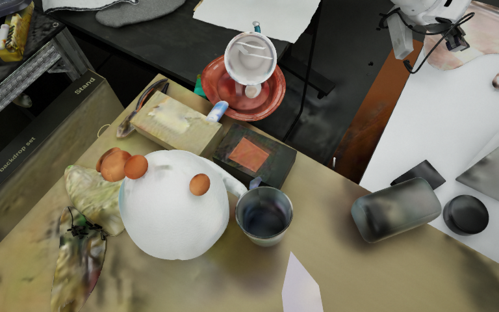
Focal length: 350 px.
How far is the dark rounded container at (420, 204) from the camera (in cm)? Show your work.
Physical size ≈ 13.5 cm
Endpoints: (356, 224), (435, 194)
Size in the image = √((435 - 356)² + (224 - 194)²) = 85 px
Distance = focal length × physical size / size in the image = 350 × 13.5 / 85 = 55.6 cm
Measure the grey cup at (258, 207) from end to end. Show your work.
Physical size ≈ 8.5 cm
Endpoints: (244, 193), (284, 233)
Size in the image = √((284 - 244)² + (233 - 193)²) = 57 px
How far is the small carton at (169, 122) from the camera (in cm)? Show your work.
Physical size ≈ 18.1 cm
Endpoints: (133, 117), (224, 131)
Size in the image = √((224 - 133)² + (131 - 117)²) = 92 px
Distance = focal length × physical size / size in the image = 350 × 18.1 / 92 = 68.9 cm
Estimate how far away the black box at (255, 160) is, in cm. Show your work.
Physical size ≈ 13.8 cm
Endpoints: (220, 143), (287, 176)
Size in the image = √((287 - 220)² + (176 - 143)²) = 75 px
Distance = focal length × physical size / size in the image = 350 × 13.8 / 75 = 64.4 cm
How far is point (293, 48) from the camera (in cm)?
179.7
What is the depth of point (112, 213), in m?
0.634
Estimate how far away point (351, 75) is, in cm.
171.4
